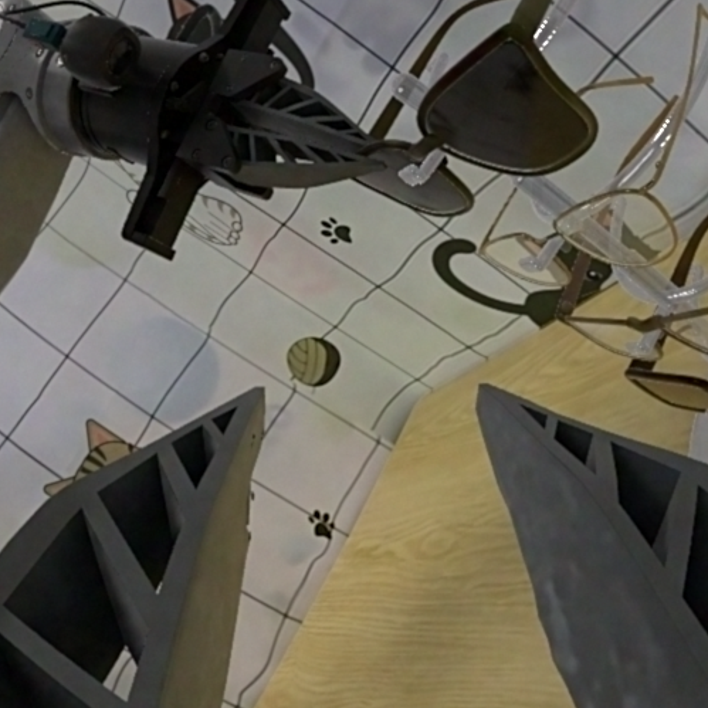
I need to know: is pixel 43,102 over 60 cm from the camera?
Nope
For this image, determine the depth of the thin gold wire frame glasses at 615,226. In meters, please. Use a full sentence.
In camera coordinates, the thin gold wire frame glasses at 615,226 has a depth of 0.207 m.
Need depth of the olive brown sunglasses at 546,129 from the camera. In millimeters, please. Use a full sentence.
Along the camera's viewing axis, the olive brown sunglasses at 546,129 is 189 mm out.
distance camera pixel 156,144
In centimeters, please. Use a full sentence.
Pixel 156,144 is at a depth of 27.1 cm.
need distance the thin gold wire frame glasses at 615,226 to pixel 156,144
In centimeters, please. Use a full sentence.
In the real scene, the thin gold wire frame glasses at 615,226 and pixel 156,144 are separated by 19.5 cm, point to point.
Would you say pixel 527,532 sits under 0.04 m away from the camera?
Nope
